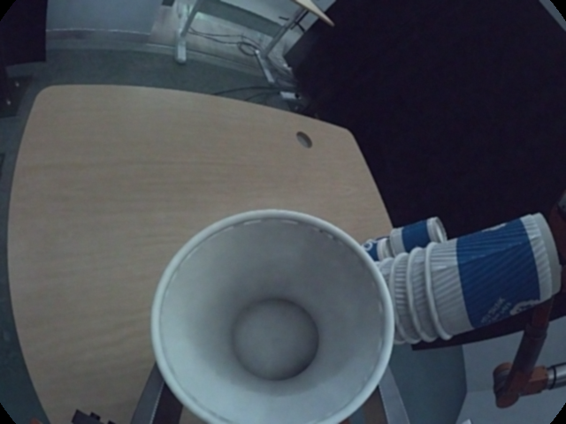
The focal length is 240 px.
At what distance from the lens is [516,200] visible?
35.78 inches

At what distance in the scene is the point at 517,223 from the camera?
0.319 ft

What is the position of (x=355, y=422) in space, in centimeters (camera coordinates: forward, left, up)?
(92.9, -41.8, -122.2)

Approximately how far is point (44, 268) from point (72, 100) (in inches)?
10.03

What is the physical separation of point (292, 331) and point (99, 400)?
239mm

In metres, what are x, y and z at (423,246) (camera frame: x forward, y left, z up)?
(0.356, -0.243, -0.061)

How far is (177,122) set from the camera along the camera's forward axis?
0.339 metres

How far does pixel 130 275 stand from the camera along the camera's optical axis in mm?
223

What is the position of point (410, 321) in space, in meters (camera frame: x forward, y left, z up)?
(0.136, -0.090, -0.078)

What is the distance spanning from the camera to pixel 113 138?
263mm

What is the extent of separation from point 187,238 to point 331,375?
25.2 centimetres

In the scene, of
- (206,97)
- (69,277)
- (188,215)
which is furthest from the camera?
(206,97)

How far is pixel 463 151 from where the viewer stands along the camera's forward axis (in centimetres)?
114.0

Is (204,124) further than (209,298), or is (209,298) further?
(204,124)

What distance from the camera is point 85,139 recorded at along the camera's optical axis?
0.234 m

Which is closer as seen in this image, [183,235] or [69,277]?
[69,277]

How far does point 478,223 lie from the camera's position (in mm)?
1125

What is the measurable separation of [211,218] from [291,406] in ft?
0.912

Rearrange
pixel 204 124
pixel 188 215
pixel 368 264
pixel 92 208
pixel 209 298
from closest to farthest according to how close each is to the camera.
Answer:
pixel 368 264, pixel 209 298, pixel 92 208, pixel 188 215, pixel 204 124

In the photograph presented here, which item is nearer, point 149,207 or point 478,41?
point 149,207

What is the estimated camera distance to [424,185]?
1.383 m

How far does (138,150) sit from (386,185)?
1.645 m

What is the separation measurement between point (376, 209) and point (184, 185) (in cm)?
49.4
